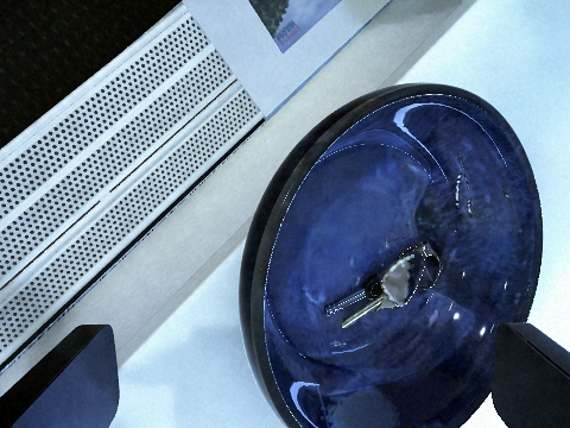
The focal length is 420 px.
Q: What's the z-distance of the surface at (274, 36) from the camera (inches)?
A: 15.3 inches.
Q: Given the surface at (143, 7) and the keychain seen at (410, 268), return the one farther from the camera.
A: The surface at (143, 7).
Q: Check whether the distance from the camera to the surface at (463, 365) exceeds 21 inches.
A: Nope.
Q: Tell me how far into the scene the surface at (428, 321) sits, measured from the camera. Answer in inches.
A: 10.7 inches.
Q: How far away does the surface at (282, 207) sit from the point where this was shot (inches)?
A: 6.2 inches.
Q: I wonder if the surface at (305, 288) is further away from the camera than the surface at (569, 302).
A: Nope.
